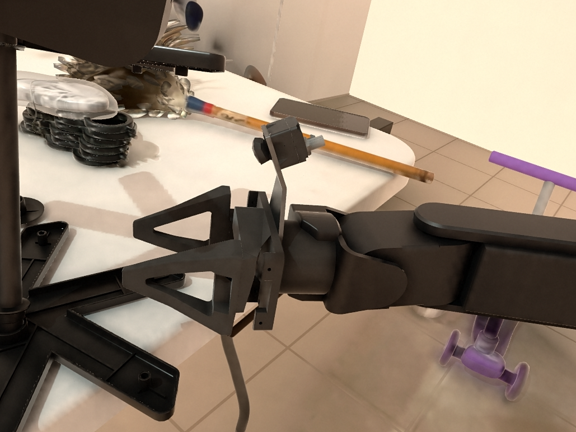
greater camera distance (the purple scooter @ (487, 358), the black flat slab @ (331, 115)) = purple scooter
closer to camera (the black rod @ (0, 115) vs pixel (435, 253)) = black rod @ (0, 115)
depth difference (pixel (68, 239) farther than pixel (315, 268)) (meters) = 0.095
pixel (284, 187) camera depth (meters) = 0.311
